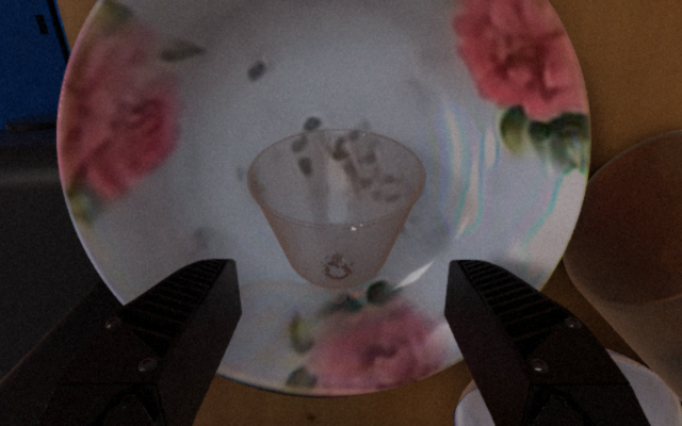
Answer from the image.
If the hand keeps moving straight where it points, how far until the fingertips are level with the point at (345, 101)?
42 mm
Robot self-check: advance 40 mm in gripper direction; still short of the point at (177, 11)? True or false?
false
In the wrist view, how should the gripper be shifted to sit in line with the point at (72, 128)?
left 98 mm, up 52 mm
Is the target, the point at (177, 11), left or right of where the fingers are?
left
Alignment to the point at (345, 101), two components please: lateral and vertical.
right 1 mm, up 56 mm
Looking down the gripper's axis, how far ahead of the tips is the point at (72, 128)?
8 mm
